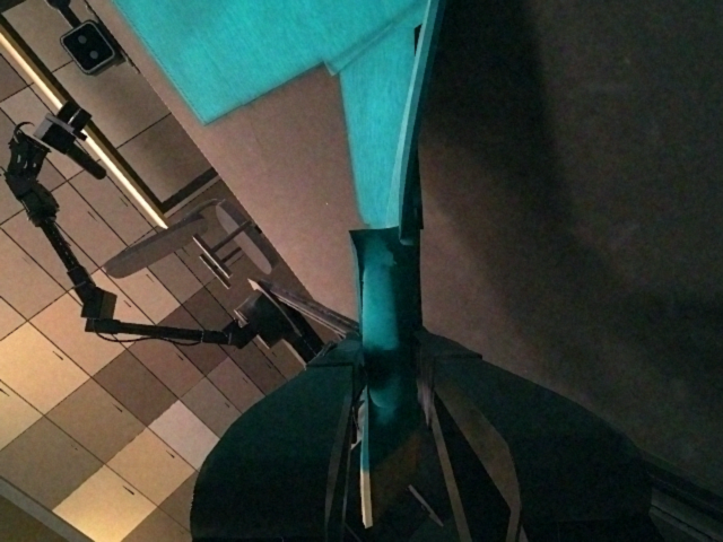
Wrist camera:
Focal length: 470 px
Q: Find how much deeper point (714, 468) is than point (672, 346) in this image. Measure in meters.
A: roughly 0.036 meters
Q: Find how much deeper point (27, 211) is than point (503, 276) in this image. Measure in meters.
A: roughly 0.568 meters
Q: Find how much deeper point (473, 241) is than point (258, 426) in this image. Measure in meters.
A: roughly 0.171 meters
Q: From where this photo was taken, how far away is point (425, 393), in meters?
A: roughly 0.130 meters
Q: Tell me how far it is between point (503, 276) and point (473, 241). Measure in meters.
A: roughly 0.025 meters
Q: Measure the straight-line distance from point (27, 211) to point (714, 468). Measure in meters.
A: roughly 0.985 meters
